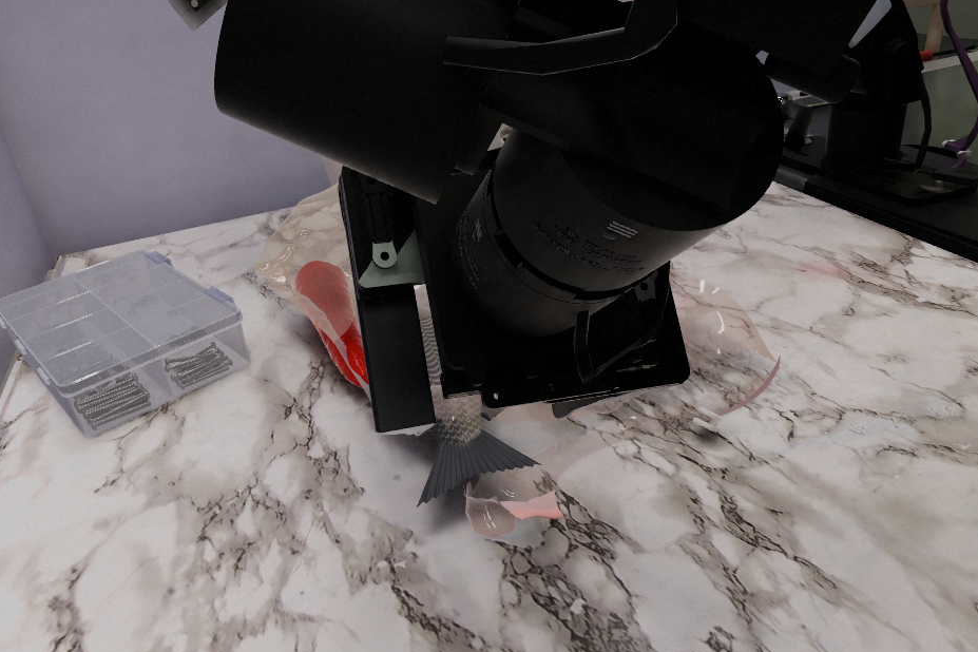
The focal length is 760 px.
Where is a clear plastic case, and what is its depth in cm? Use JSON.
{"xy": [150, 323], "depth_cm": 54.4}
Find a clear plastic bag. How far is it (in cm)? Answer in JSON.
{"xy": [519, 495], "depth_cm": 38.6}
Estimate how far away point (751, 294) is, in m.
0.558
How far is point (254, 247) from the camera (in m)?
0.780
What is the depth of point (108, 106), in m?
0.819
